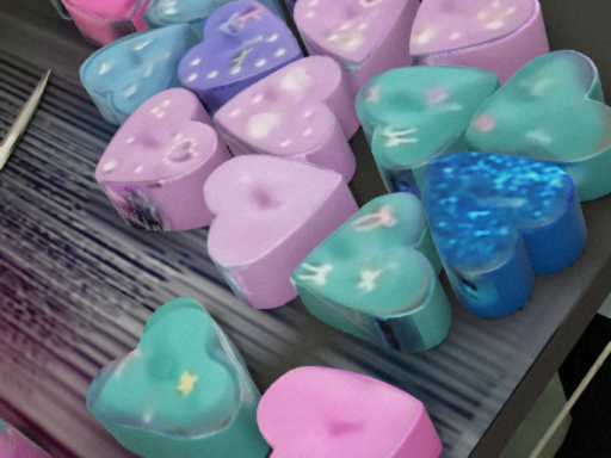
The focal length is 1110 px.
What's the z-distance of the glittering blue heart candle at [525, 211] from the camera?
around 0.284 meters
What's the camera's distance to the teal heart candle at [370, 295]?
around 0.288 meters
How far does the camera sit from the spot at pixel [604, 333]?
around 0.726 meters
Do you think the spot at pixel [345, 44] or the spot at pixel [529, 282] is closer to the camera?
the spot at pixel [529, 282]
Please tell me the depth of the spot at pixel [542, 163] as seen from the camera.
around 0.290 meters
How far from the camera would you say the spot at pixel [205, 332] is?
around 0.294 meters
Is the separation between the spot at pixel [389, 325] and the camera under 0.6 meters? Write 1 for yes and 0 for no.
1
